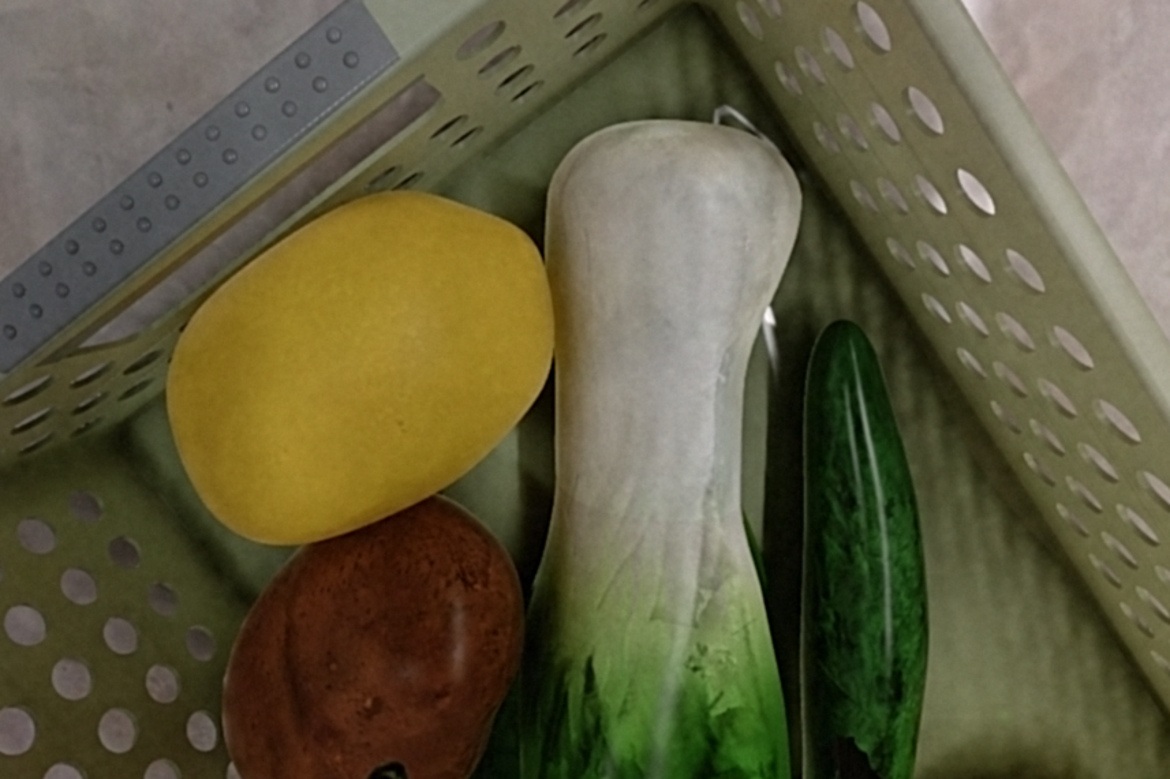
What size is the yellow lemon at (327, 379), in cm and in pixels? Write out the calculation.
True span ~ 7.6 cm
Edges: (179, 454), (545, 271)
Span in the image = sqrt((545 - 179)**2 + (454 - 271)**2) = 409 px
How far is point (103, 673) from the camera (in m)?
0.170
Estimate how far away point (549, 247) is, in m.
0.159
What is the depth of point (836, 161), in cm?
16.6
